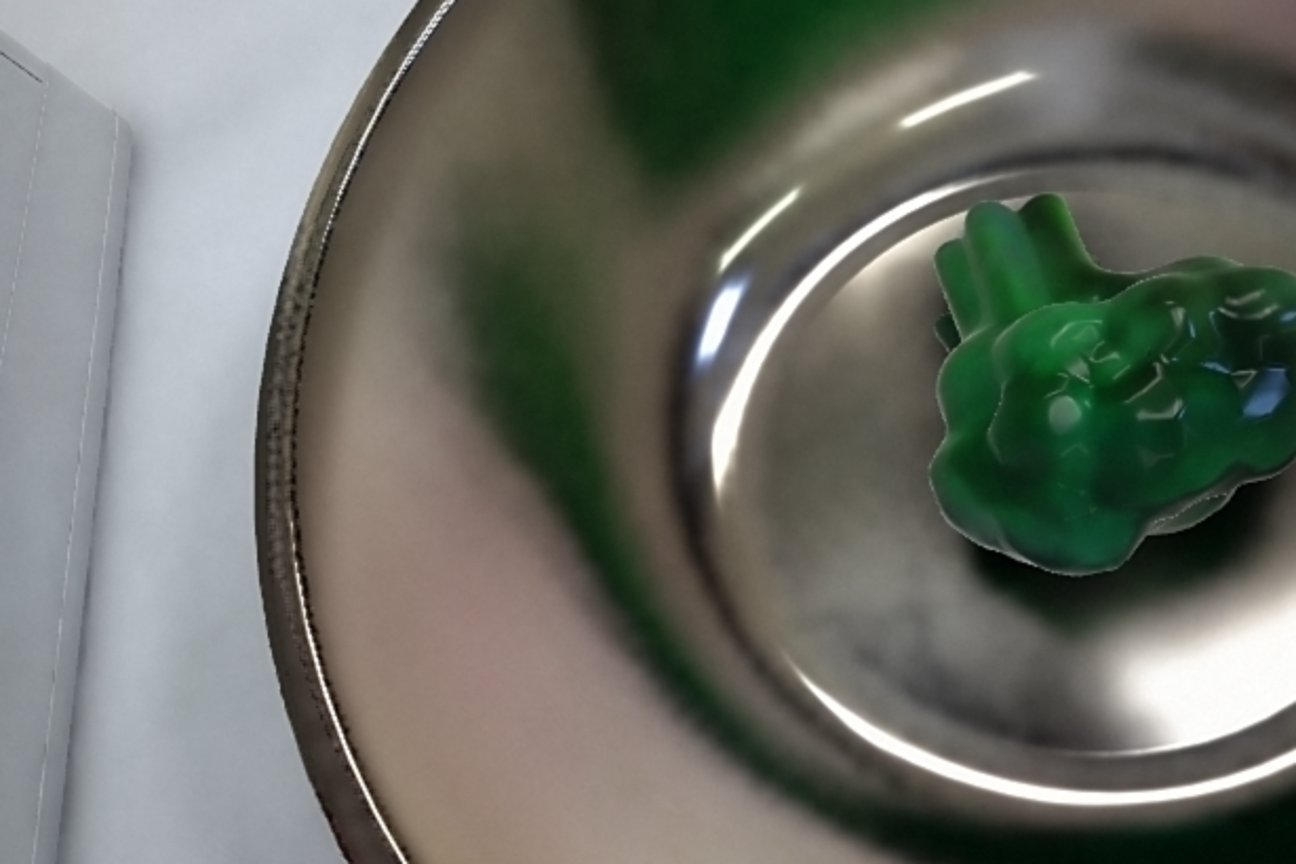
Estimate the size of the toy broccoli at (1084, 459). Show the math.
Actual span ≈ 4.2 cm
Endpoints: (1048, 570), (1147, 270)
Apparent span = sqrt((1147 - 1048)^2 + (570 - 270)^2) = 316 px
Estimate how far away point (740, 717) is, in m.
0.152
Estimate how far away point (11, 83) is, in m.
0.267
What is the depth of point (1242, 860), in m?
0.123
